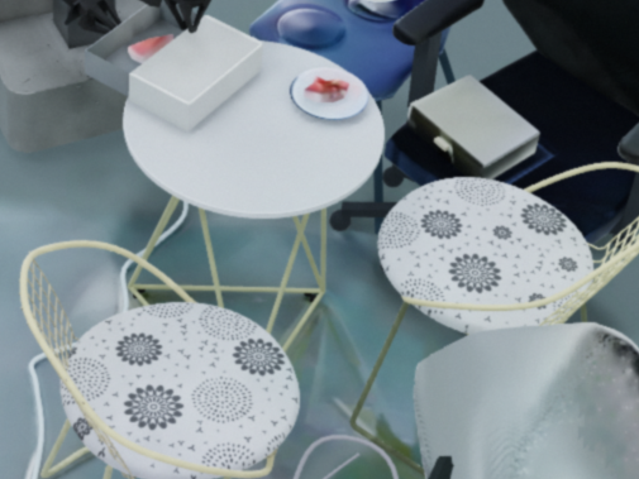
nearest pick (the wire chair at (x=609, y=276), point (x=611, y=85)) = The wire chair at (x=609, y=276).
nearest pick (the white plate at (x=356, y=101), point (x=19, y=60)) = The white plate at (x=356, y=101).
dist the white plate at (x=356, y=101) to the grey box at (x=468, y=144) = 1.1 feet.
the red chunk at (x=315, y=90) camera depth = 10.4 feet.
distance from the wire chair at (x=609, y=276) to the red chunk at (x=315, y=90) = 2.3 feet.
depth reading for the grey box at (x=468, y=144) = 11.1 feet.
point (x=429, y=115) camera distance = 11.3 feet.
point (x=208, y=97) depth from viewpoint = 10.1 feet.
